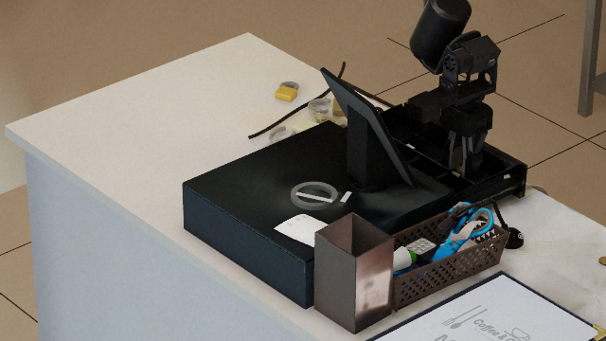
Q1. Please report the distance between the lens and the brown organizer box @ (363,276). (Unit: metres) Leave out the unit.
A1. 3.13

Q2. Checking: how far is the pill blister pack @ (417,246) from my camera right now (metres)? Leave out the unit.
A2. 3.31

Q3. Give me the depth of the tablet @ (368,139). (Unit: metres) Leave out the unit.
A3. 3.34

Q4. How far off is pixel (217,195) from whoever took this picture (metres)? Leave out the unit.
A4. 3.36

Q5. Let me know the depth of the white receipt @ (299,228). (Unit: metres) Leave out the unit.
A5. 3.25

